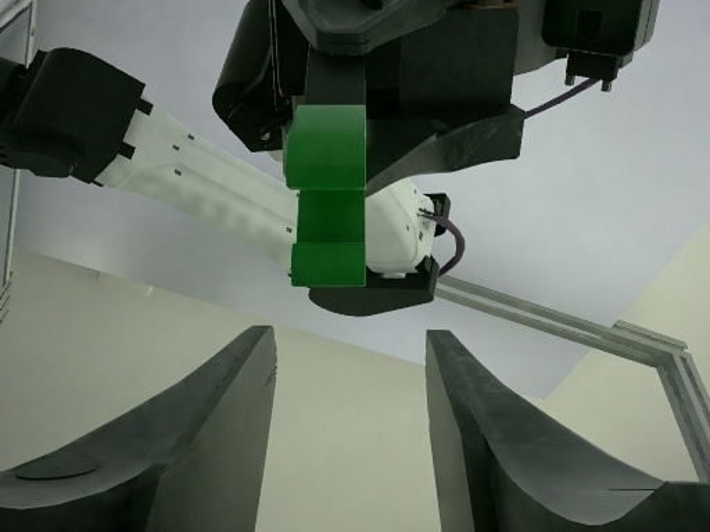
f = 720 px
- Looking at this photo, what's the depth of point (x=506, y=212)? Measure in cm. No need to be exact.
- 95 centimetres.
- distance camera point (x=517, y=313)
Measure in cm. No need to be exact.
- 107 centimetres.
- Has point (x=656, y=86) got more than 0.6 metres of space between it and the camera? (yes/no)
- Yes.
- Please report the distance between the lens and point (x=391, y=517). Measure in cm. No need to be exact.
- 163 centimetres.
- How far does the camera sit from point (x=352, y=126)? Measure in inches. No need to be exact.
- 6 inches.
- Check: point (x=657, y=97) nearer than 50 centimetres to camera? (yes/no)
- No.
